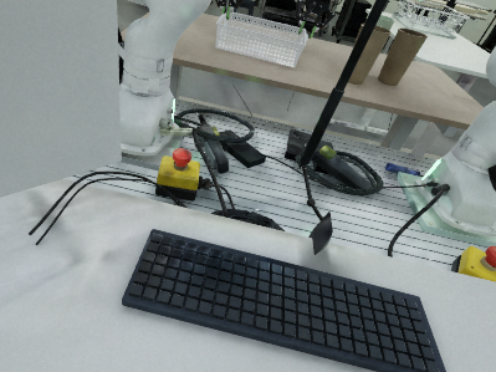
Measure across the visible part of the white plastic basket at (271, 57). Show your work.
Real size ≈ 27.7 cm
Edges: (217, 27), (304, 49)
Apparent size = √((304 - 217)² + (49 - 27)²) = 90 px
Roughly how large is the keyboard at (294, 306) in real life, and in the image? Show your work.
Real size ≈ 43.1 cm
Edges: (135, 266), (436, 343)
Apparent size = √((436 - 135)² + (343 - 266)²) = 311 px
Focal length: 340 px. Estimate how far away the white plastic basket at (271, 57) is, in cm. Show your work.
Depth = focal length × real size / apparent size = 340 × 27.7 / 90 = 104.6 cm
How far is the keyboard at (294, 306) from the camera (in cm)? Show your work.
Depth = focal length × real size / apparent size = 340 × 43.1 / 311 = 47.1 cm
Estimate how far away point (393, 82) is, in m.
1.107
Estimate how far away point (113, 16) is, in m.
0.366
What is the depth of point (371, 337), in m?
0.457
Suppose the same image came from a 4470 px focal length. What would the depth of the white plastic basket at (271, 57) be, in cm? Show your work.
Depth = focal length × real size / apparent size = 4470 × 27.7 / 90 = 1375.8 cm
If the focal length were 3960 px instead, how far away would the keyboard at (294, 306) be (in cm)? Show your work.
Depth = focal length × real size / apparent size = 3960 × 43.1 / 311 = 548.8 cm
